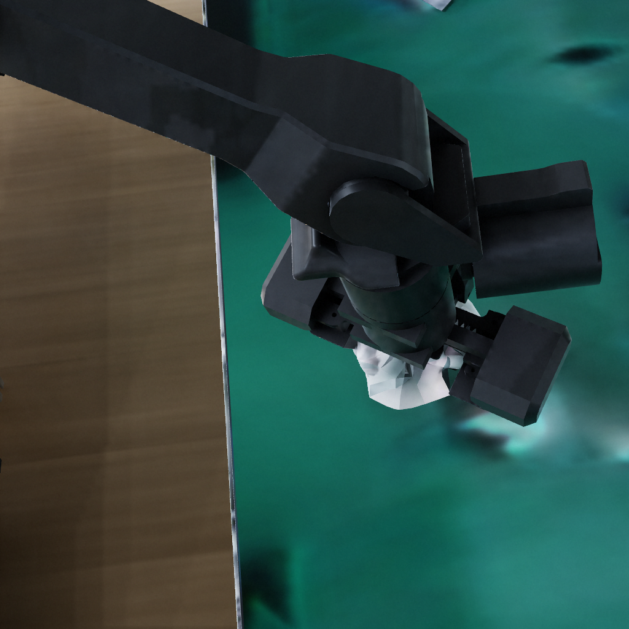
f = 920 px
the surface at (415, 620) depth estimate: 0.557 metres
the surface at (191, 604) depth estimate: 1.299 metres
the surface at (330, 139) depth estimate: 0.377 metres
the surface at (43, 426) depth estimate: 1.491 metres
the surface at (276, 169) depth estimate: 0.394 metres
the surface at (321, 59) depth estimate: 0.406 metres
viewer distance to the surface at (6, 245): 1.739 metres
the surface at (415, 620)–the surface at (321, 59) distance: 0.339 metres
